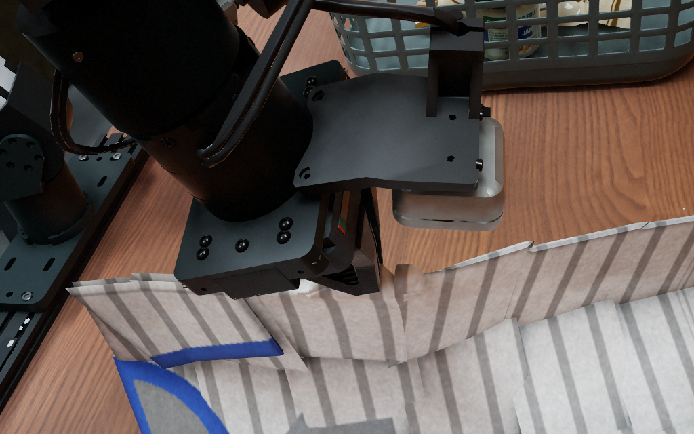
Q1. Determine whether pixel (241, 385) is located at a distance greater than 100cm from the camera.
A1. no

Q2. Pixel (123, 432) or pixel (383, 121): which one is nearer the camera?
A2. pixel (383, 121)

Q3. Can you measure pixel (383, 121) to pixel (241, 385) (cm)?
A3. 26.7cm

Q4. From where this photo was taken, how far away is pixel (146, 123) (cm)?
A4. 27.1cm

Q5. Could you estimate how far pixel (386, 156) is from the camera (cm)?
A5. 28.8cm

